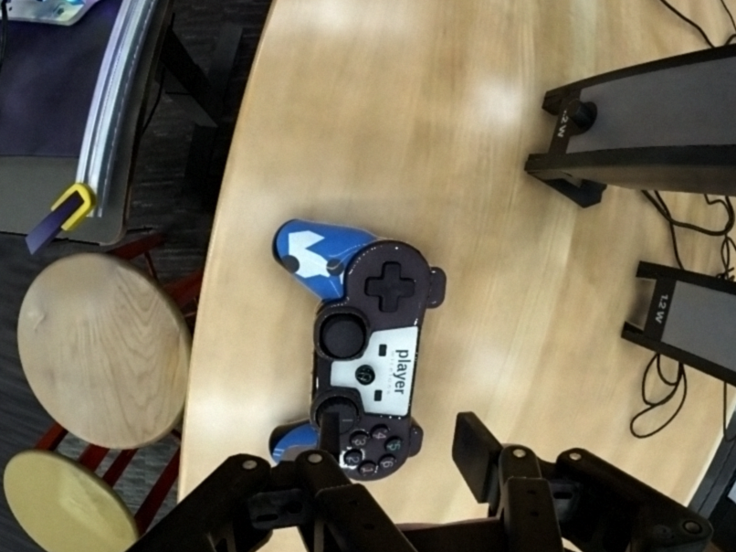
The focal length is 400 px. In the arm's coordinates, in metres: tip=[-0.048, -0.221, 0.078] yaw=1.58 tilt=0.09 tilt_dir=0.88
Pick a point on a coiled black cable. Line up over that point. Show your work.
Coiled black cable: pixel (635, 418)
Going straight down, the gripper lands at: (375, 380)
Gap right in the image ~ 0.253 m
Gap up in the image ~ -0.065 m
Image right, in the arm's axes = (cos(yaw), sin(yaw)) = (cos(1.58), sin(1.58)) = (-0.009, 1.000)
Image up, in the arm's axes = (-sin(yaw), cos(yaw)) = (-1.000, -0.009)
Move = gap right * image right + gap up * image up = 0.253 * (-0.009, 1.000) + (-0.065) * (-1.000, -0.009) = (0.063, 0.254) m
Target = tip + move = (-0.048, -0.221) + (0.063, 0.254) = (0.015, 0.033) m
Length of the move = sqrt(0.063**2 + 0.254**2) = 0.262 m
Lined up to begin with (within 0.02 m)? 0.262 >= 0.02, so no
